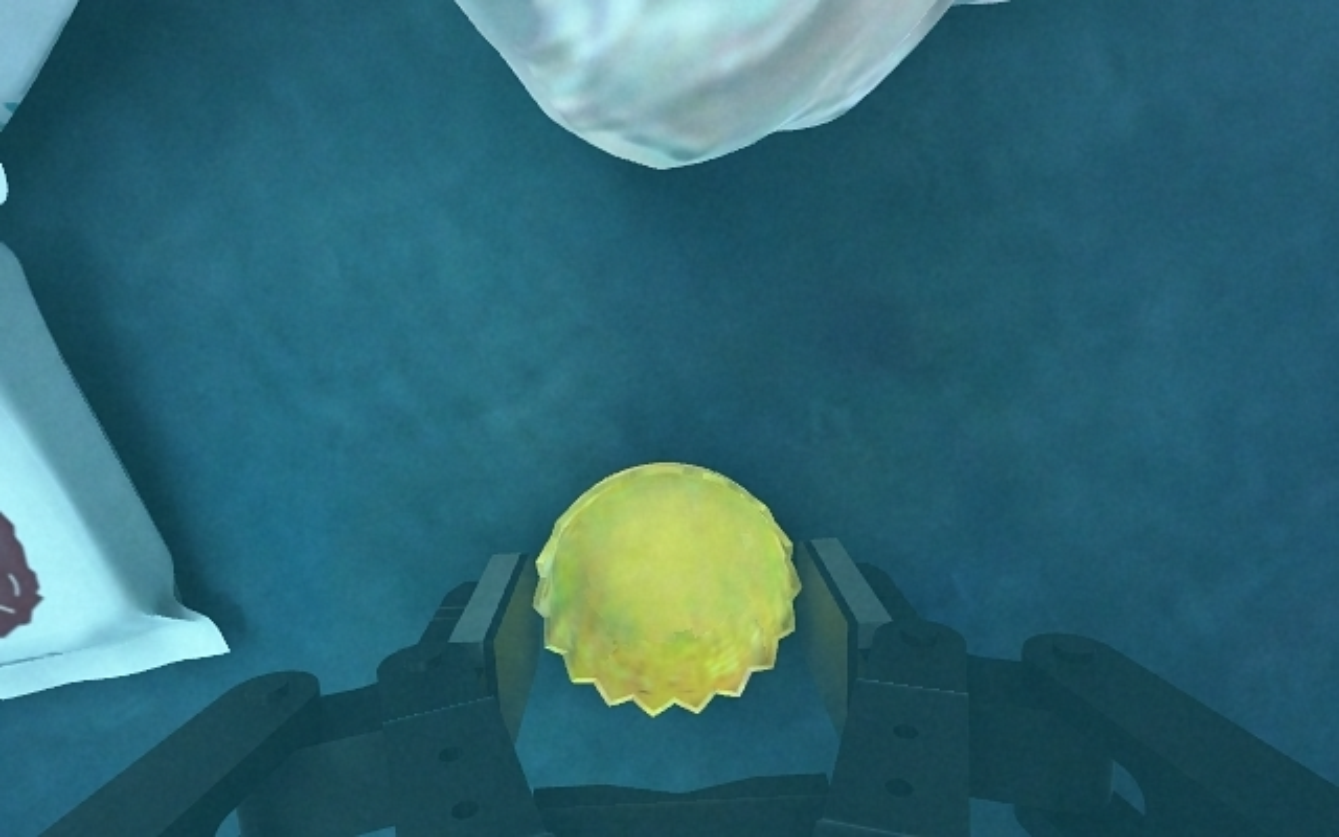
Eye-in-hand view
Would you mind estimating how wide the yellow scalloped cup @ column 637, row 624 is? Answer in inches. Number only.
1.8
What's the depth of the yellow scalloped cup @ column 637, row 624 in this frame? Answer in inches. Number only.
6.6
